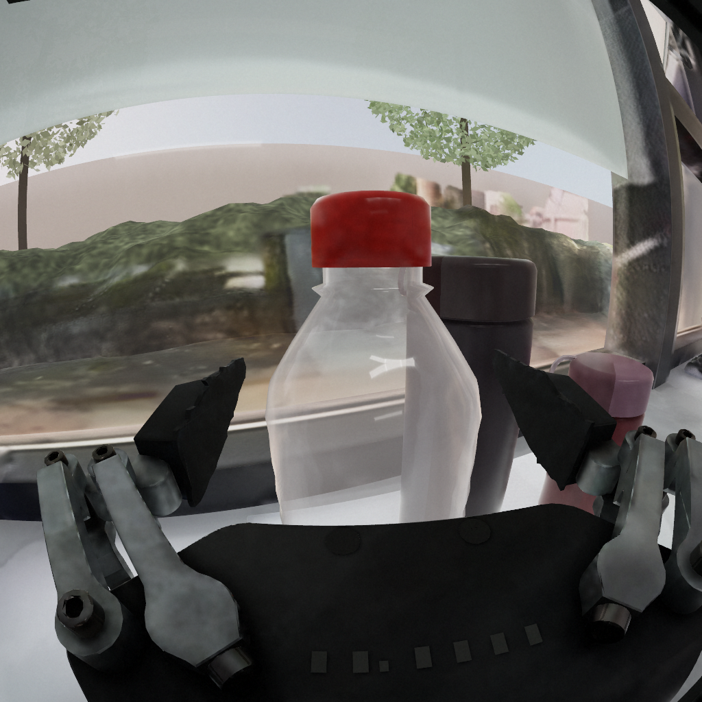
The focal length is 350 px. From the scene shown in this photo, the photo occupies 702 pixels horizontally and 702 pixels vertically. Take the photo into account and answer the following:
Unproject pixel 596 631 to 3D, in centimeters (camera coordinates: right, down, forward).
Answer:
(2.9, 3.3, 2.4)

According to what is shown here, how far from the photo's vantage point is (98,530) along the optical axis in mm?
58

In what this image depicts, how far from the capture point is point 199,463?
7.8 centimetres

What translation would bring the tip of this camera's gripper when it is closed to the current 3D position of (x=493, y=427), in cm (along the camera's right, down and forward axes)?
(6.4, 3.8, 2.6)

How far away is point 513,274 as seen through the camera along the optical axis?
141 millimetres

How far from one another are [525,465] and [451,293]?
25.6 cm

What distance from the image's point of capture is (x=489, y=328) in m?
0.147

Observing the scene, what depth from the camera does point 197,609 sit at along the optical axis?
0.090 feet

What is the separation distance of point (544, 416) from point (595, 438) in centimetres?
1.8

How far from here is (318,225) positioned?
7.8 cm

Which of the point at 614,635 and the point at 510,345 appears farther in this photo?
the point at 510,345

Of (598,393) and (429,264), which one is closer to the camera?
(429,264)

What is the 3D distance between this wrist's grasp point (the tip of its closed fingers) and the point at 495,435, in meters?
0.083

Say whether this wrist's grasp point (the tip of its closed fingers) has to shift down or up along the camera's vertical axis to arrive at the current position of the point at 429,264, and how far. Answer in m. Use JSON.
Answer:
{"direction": "up", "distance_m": 0.021}

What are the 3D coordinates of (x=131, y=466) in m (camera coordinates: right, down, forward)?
(-0.047, 0.025, 0.061)

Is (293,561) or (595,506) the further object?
(595,506)

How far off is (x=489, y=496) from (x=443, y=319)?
0.105m

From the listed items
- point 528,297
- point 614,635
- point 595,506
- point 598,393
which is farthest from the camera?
point 598,393

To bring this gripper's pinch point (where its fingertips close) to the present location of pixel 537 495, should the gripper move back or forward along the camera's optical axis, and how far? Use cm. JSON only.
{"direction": "forward", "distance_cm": 13.1}

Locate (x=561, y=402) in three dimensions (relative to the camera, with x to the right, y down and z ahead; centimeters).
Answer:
(5.4, 1.3, 7.8)

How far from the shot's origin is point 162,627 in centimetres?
2.5

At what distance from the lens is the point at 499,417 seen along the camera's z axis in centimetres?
16.0

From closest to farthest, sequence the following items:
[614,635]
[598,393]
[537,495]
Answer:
[614,635] < [598,393] < [537,495]

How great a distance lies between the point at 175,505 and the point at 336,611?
5.0cm

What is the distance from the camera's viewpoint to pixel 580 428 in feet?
0.228

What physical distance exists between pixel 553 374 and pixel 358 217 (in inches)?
2.89

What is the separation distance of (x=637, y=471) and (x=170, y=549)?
2.81 inches
